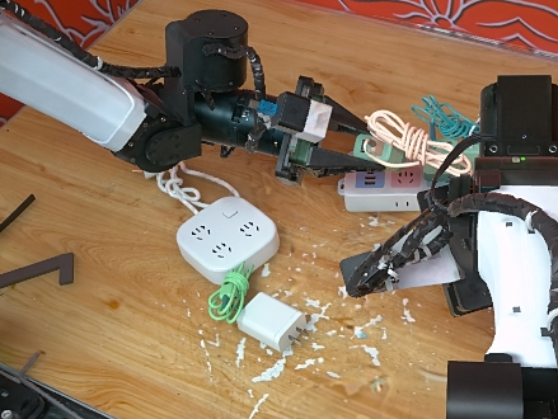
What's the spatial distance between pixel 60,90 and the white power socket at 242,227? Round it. Somewhere around 12 inches.
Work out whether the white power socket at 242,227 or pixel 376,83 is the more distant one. Probably pixel 376,83.
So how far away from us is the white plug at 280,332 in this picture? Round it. It's 34 inches away.
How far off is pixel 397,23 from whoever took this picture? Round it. 51 inches or so.
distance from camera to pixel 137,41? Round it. Approximately 52 inches.
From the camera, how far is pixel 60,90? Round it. Looks like 29 inches.
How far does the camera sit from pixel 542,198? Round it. It's 18 inches away.
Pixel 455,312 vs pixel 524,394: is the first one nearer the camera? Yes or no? No
